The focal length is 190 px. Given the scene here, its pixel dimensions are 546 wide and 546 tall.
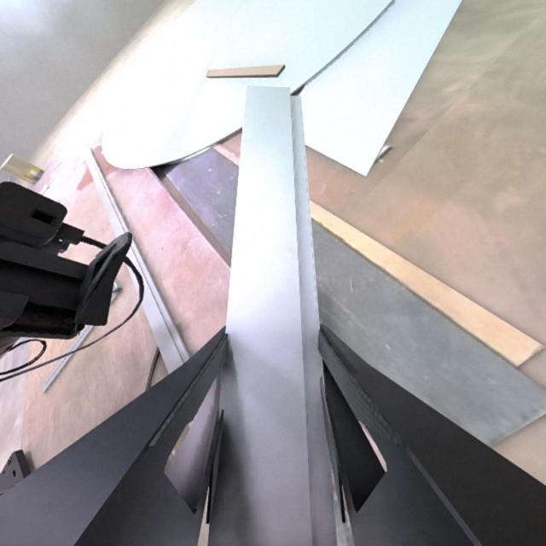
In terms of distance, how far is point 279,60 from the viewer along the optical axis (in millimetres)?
596

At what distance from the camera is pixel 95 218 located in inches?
26.21

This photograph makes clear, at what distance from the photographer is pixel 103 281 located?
14.5 centimetres

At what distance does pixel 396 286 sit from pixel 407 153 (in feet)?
0.83

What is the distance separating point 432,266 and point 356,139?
297 millimetres

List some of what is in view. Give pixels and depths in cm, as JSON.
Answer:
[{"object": "long light-tan strip", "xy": [445, 301], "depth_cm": 24.0}, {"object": "grey profile", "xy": [265, 438], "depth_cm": 7.3}]

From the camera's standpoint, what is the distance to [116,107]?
108.2 cm

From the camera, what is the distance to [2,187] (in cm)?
15.8

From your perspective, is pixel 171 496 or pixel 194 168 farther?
pixel 194 168

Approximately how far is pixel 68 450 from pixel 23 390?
946mm

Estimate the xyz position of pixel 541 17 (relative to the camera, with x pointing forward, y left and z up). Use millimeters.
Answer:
(321, -464, 442)

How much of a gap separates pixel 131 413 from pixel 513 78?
61.4cm

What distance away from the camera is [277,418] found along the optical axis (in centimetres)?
7.5

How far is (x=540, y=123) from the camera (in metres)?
0.27

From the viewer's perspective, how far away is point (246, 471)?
69 millimetres

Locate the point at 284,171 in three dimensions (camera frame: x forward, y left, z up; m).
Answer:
(0.120, -0.007, 0.065)

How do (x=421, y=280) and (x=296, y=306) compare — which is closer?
(x=296, y=306)

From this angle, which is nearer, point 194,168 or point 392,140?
point 392,140
